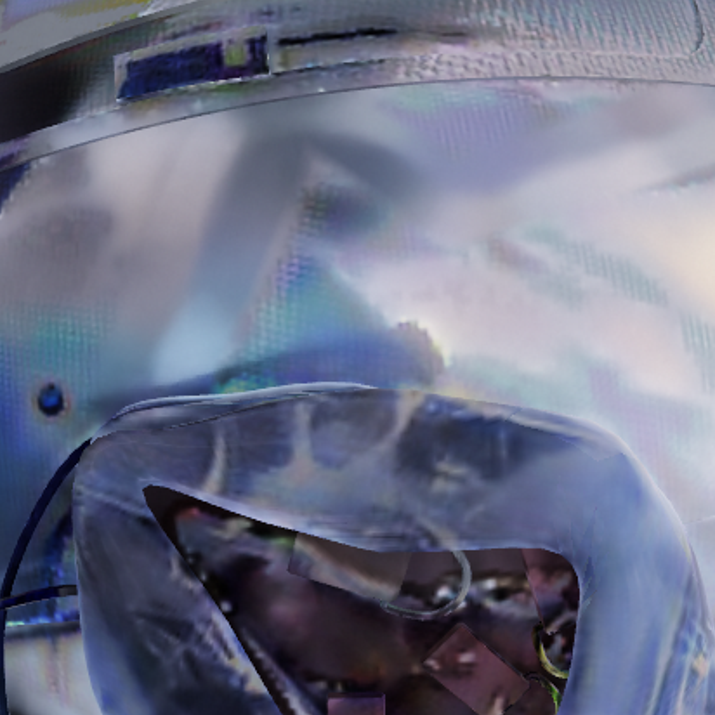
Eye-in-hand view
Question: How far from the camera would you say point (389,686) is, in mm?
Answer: 149 mm

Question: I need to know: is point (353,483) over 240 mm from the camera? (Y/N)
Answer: N

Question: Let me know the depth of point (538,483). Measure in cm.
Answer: 12 cm

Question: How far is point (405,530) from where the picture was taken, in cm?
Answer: 13 cm

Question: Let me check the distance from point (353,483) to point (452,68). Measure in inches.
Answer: 5 in

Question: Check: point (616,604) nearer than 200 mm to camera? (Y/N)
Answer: Y

